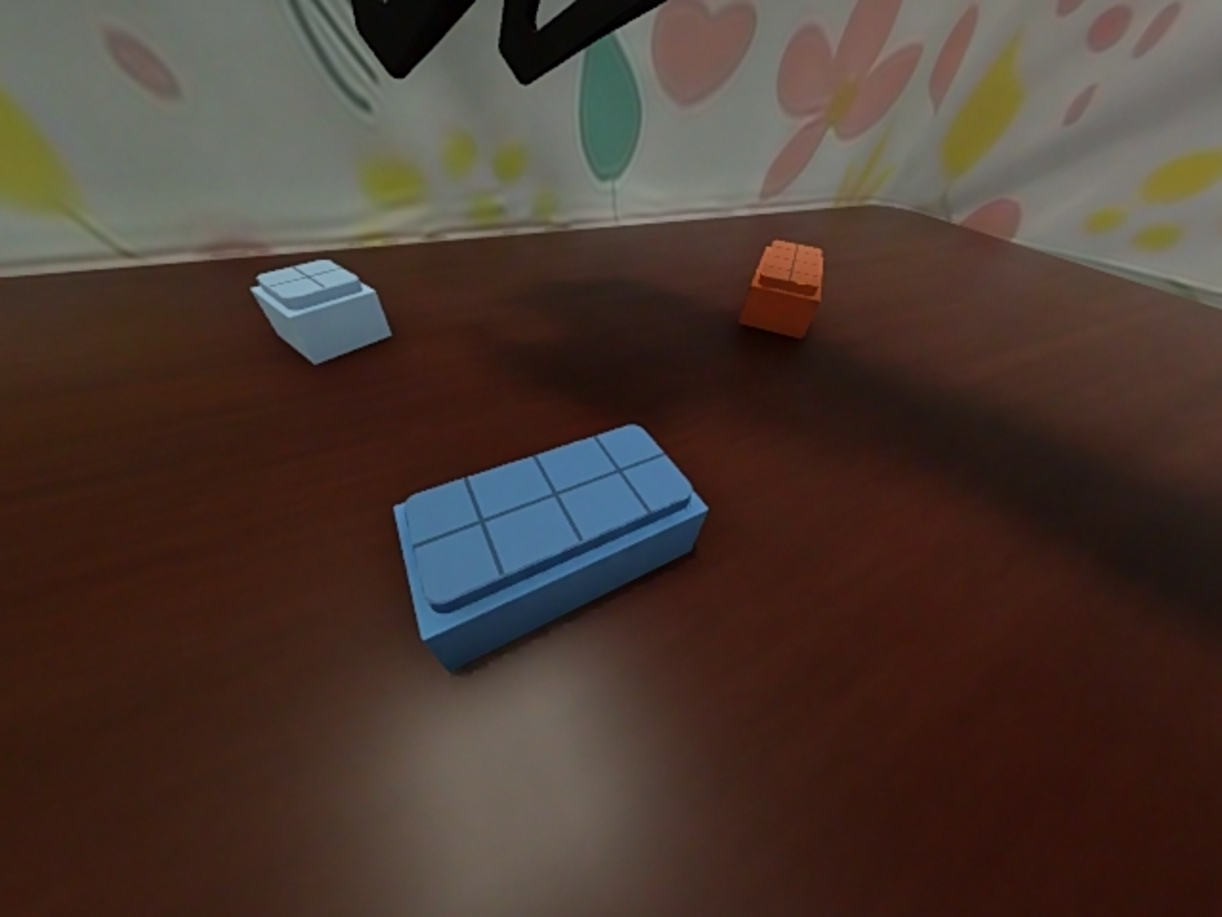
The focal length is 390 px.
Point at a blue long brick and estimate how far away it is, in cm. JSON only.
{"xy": [470, 574], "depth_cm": 7.0}
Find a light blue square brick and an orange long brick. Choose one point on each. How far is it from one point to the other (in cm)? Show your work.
Light blue square brick: at (321, 310), depth: about 14.0 cm
Orange long brick: at (799, 277), depth: about 18.1 cm
Difference across the image: about 19.6 cm
Depth difference = 18.1 - 14.0 = 4.1 cm
Total distance = sqrt(difference across the image^2 + depth difference^2) = sqrt(19.6^2 + 4.1^2) = 20.0 cm
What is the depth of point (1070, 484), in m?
0.13
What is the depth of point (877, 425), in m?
0.15
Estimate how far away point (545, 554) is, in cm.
7.4
